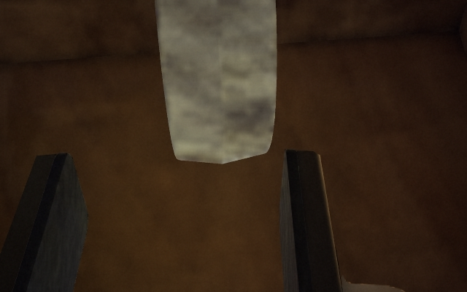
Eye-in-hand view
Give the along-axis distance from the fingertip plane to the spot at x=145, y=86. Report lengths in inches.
3.6 inches.
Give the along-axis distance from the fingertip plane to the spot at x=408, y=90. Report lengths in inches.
3.1 inches.
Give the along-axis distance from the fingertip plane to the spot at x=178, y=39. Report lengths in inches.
0.8 inches.
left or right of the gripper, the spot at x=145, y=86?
Left.
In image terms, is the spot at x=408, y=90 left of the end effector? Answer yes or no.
No.
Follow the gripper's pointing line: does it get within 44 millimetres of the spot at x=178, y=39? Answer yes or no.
Yes.
